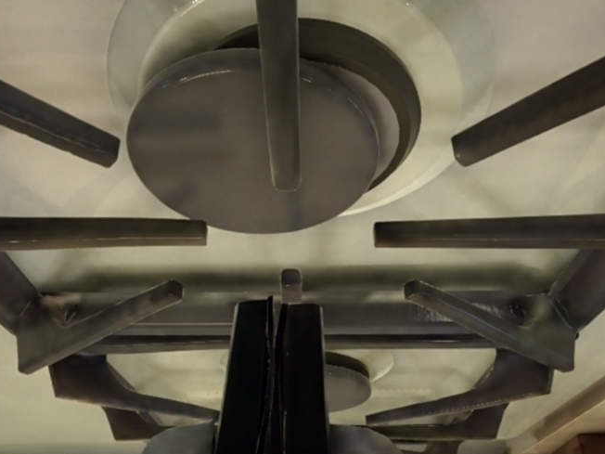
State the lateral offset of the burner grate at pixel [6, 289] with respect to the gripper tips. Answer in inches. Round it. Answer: left by 4 in
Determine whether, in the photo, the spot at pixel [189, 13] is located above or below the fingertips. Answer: above
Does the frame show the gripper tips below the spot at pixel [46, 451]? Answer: no
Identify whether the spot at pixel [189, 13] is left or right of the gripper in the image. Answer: left
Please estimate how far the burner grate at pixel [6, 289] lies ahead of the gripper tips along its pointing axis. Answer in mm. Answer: around 81 mm
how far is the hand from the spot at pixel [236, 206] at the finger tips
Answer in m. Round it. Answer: around 0.07 m
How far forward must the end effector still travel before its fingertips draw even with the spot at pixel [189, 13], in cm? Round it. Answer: around 6 cm
